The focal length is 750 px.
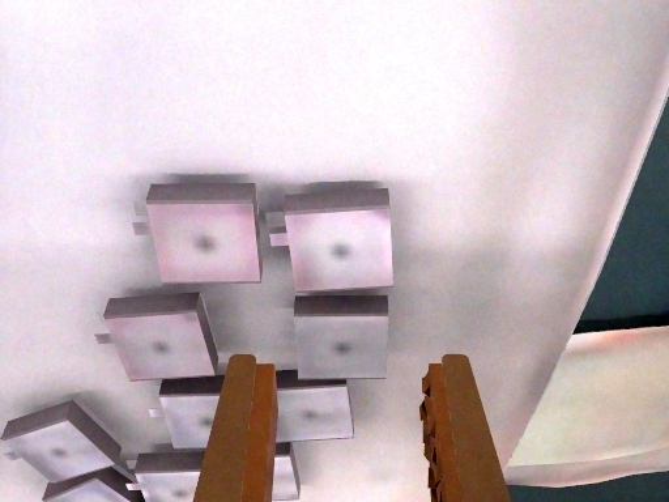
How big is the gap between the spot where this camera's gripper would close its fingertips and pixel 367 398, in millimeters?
31

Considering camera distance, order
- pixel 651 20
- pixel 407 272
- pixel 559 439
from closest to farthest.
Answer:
pixel 651 20
pixel 407 272
pixel 559 439

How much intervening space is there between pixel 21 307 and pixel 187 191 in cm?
4.6

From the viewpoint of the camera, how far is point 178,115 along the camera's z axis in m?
0.114

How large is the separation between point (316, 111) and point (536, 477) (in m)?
0.200

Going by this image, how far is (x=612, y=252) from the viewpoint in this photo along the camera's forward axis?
0.691 ft

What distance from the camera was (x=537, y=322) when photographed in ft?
0.463

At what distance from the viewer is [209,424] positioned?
14.8cm

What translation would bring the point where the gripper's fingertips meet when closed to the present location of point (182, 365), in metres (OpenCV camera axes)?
(-0.030, -0.002, 0.012)

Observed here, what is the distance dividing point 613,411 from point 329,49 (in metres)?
0.183

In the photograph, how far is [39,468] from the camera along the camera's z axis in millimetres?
158

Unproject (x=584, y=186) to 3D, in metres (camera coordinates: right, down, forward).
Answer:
(0.040, -0.010, 0.122)

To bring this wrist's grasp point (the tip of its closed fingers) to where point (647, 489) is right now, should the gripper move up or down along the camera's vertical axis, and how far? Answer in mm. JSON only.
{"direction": "down", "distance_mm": 67}

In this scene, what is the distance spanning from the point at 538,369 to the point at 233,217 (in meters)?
0.071

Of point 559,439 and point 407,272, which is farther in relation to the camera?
point 559,439

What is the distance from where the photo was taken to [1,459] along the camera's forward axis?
0.169 metres

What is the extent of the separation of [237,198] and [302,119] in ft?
0.051

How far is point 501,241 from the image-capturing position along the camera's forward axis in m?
0.129

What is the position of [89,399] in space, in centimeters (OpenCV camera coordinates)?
(-5.0, 3.1, 15.5)

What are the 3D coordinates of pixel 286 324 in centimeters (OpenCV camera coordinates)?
(-0.9, 1.4, 14.2)

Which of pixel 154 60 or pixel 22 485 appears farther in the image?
pixel 22 485

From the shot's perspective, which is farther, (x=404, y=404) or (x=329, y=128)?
(x=404, y=404)

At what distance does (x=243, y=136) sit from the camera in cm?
11.6

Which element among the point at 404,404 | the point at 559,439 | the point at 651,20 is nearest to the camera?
the point at 651,20

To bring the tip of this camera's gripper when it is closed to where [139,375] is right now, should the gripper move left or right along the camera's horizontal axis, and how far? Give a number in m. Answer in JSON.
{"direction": "left", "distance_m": 0.038}

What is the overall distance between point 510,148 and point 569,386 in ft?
0.454

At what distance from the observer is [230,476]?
104 mm
